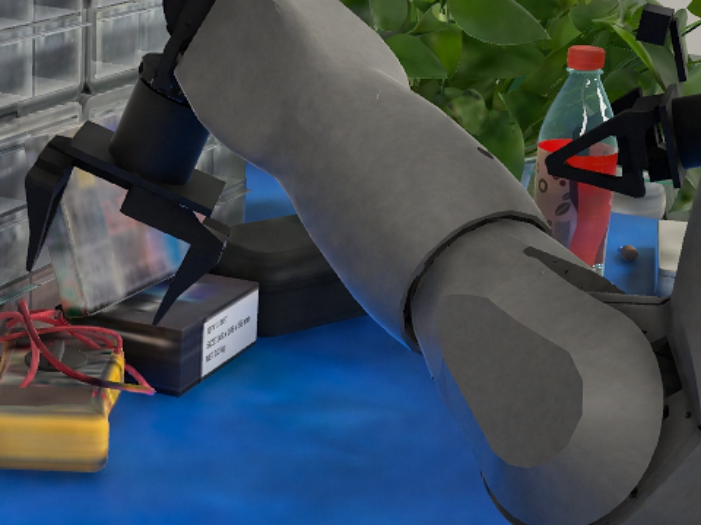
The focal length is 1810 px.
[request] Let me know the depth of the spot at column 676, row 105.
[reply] Roughly 141.3 cm.
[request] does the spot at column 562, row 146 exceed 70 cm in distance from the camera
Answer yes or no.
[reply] Yes.
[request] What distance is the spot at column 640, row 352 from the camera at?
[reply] Roughly 80.1 cm.
